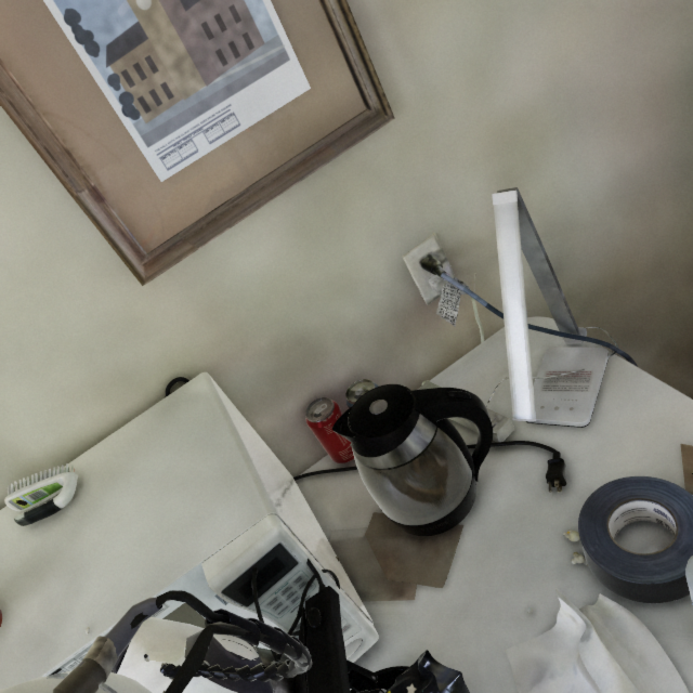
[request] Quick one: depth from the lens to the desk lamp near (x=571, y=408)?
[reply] Measured from the camera, the desk lamp near (x=571, y=408) is 104.4 centimetres away.
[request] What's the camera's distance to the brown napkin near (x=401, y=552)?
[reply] Relative to the camera, the brown napkin near (x=401, y=552) sits at a depth of 99.9 centimetres.
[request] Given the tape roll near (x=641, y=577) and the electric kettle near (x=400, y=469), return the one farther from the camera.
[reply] Looking at the tape roll near (x=641, y=577) and the electric kettle near (x=400, y=469), the one further back is the electric kettle.
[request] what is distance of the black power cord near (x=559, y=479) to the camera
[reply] The camera is separated from the black power cord near (x=559, y=479) by 94.9 centimetres.
